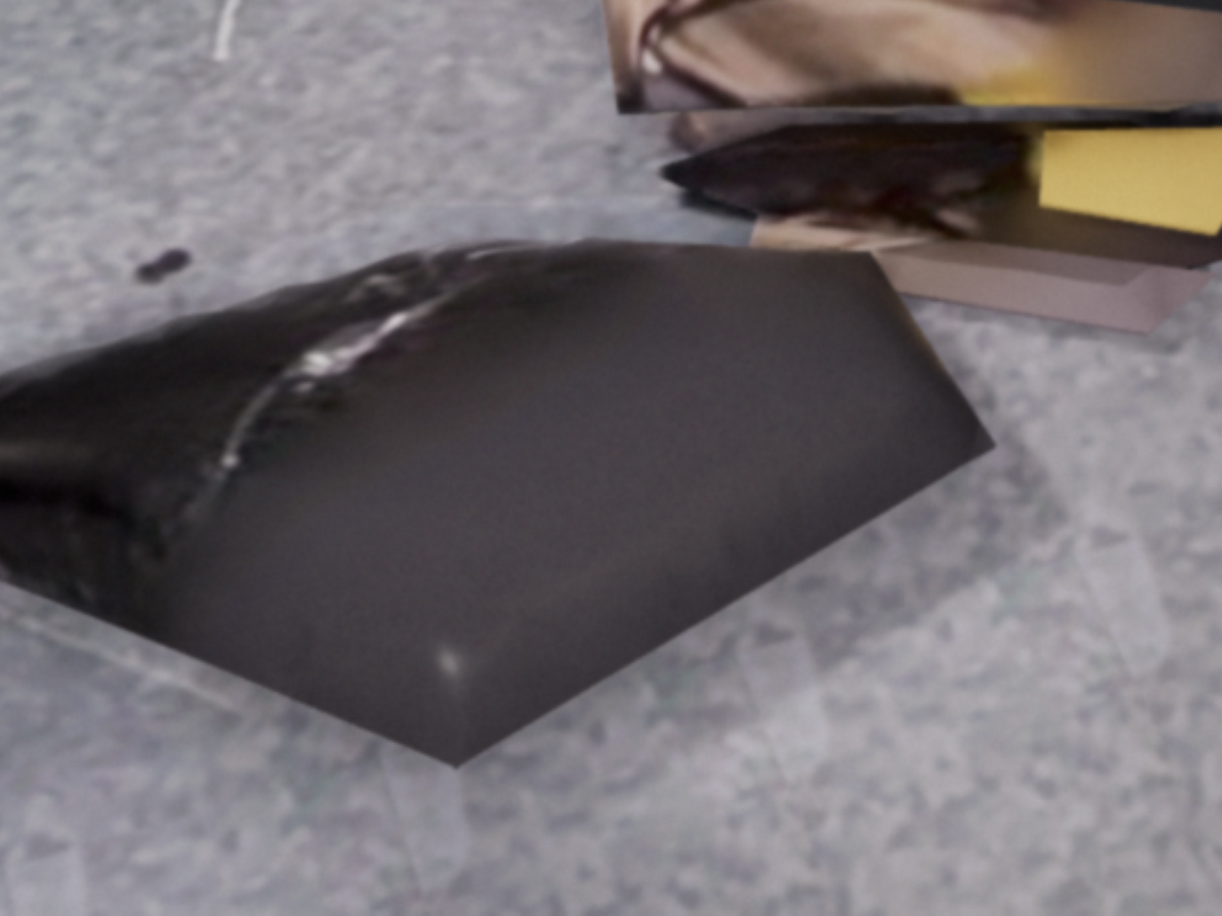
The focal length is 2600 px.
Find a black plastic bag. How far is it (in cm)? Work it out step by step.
Location: (455, 423)
Edges: (354, 269), (492, 746)
Size in the image = sqrt((492 - 354)**2 + (746 - 269)**2) = 497 px
True size ~ 14.9 cm
Distance = focal length * true size / size in the image = 2600 * 14.9 / 497 = 77.9 cm
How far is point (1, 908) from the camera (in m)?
0.720
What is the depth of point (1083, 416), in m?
0.809
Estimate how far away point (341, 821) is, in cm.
73.5
